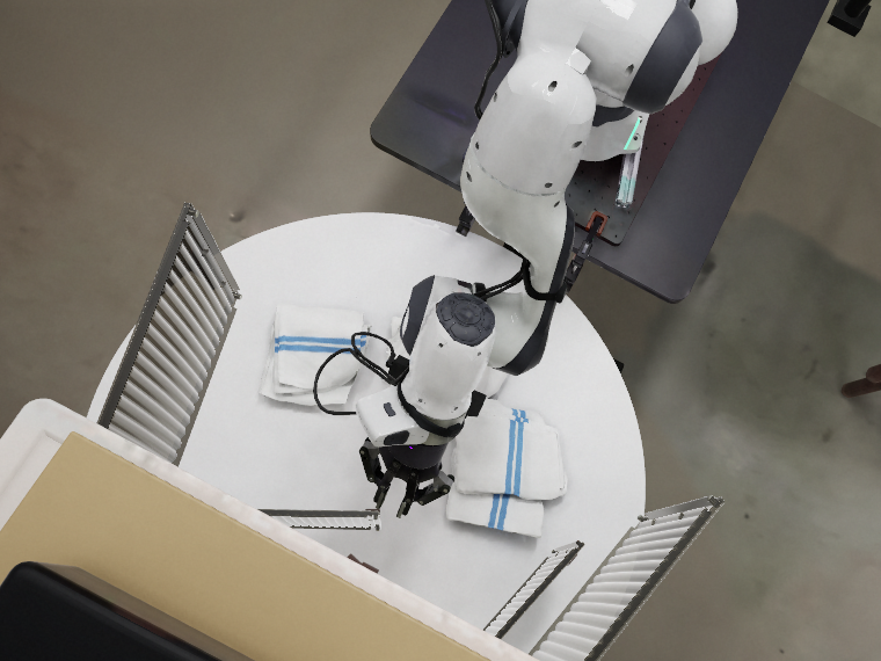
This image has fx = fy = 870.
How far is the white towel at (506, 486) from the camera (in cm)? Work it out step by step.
Actual size ~ 19.9 cm
Edge pixels: (498, 528), (521, 410)
Size in the image = sqrt((521 - 498)**2 + (528 - 410)**2) = 120 px
Distance = focal length * actual size / size in the image = 870 * 19.9 / 120 = 144.3 cm
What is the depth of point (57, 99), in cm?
227.8
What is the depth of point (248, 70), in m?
2.372
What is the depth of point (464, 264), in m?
1.526
